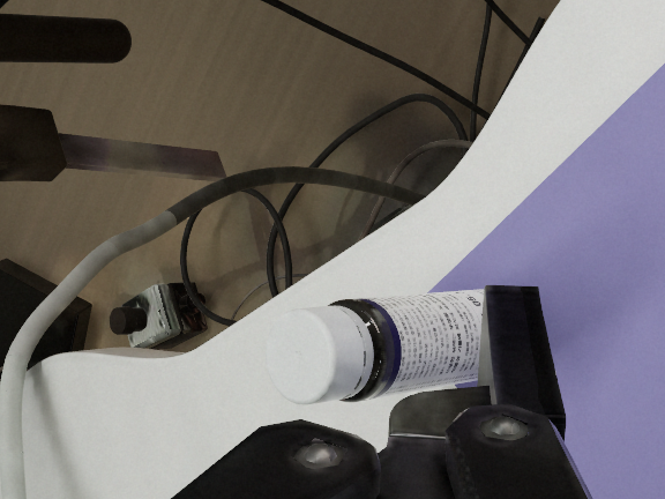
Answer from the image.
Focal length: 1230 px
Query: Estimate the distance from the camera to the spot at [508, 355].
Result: 14.4 centimeters
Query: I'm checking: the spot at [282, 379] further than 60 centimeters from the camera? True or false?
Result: False
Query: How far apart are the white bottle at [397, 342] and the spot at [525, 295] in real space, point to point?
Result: 12.2 centimeters
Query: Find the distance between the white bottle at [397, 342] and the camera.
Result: 28.1 centimeters
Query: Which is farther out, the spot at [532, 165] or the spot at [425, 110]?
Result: The spot at [425, 110]
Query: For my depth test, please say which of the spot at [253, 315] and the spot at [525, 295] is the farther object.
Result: The spot at [253, 315]
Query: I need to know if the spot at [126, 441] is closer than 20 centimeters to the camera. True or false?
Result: False
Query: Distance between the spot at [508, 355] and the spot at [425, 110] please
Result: 114.2 centimeters
